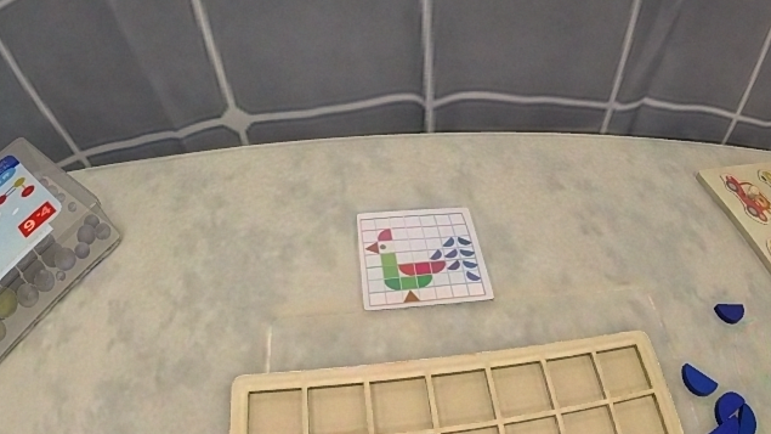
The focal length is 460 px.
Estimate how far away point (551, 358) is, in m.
0.215
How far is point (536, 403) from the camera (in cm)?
20.5
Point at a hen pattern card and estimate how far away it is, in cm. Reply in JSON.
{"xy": [407, 272], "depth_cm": 25.3}
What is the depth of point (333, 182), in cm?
30.1
